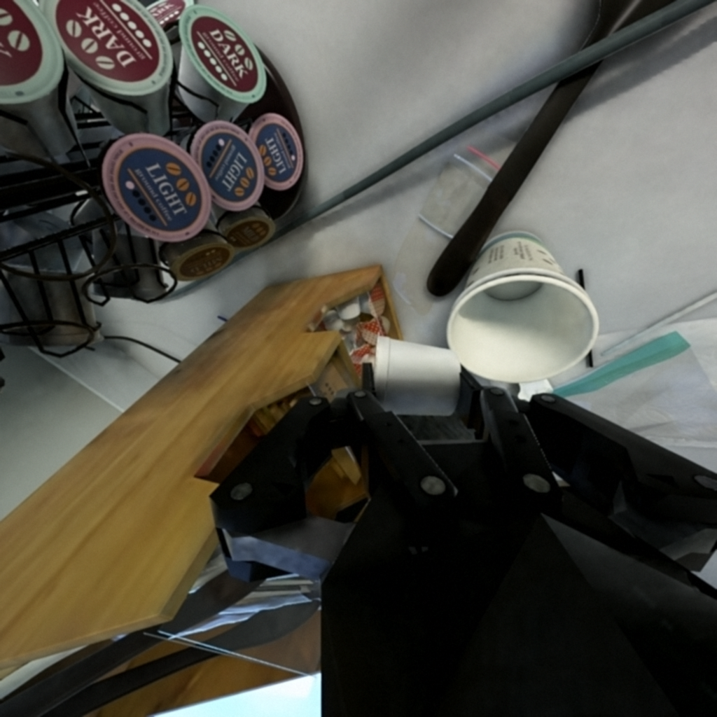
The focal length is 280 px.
shallower of the small white container located at x=403, y=363 and the paper cup located at x=538, y=346:
the small white container
sensor-to-black spoon located at x=548, y=119 distance:
189 millimetres
depth at the thin grey-green rod located at x=618, y=43:
160 millimetres
